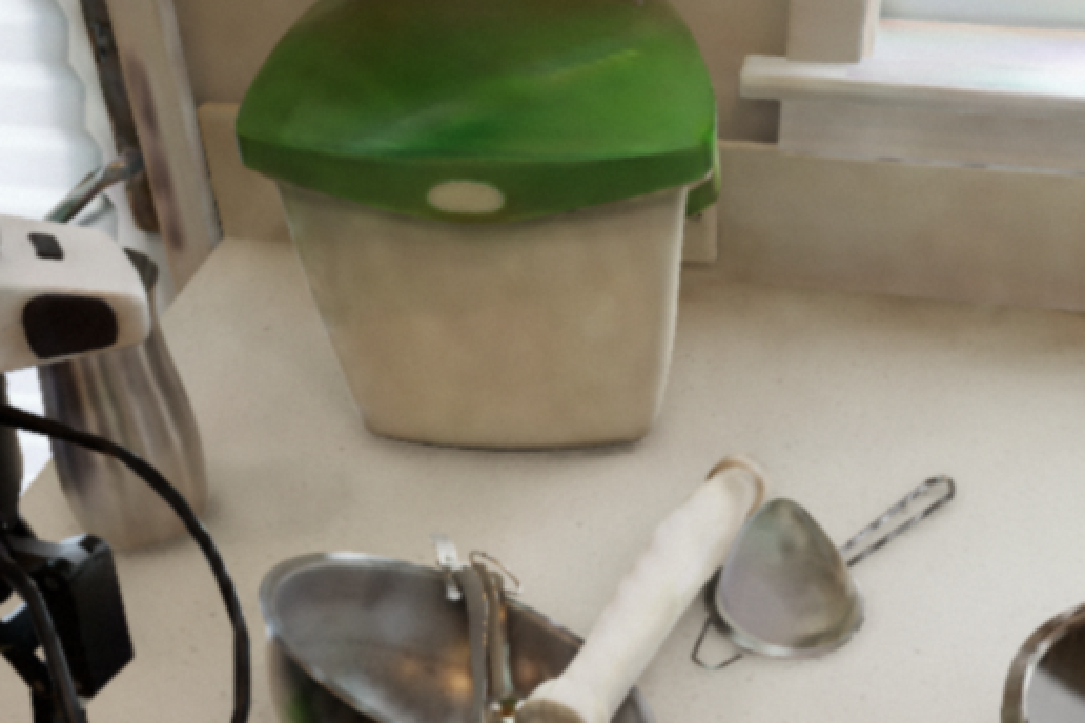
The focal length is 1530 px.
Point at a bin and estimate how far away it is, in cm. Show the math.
Position in the image: (530, 160)
Opposite edges: (286, 218), (687, 218)
Apparent span = 687 - 286 = 401 px
True span: about 23.0 cm
Depth = focal length * true span / apparent span = 1530 * 23.0 / 401 = 87.8 cm
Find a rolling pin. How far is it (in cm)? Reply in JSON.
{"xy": [575, 700], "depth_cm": 69.0}
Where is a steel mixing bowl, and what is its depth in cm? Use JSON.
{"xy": [375, 694], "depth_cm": 78.2}
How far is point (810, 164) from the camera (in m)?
1.075
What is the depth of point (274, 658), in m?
0.666
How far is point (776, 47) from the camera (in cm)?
104.3
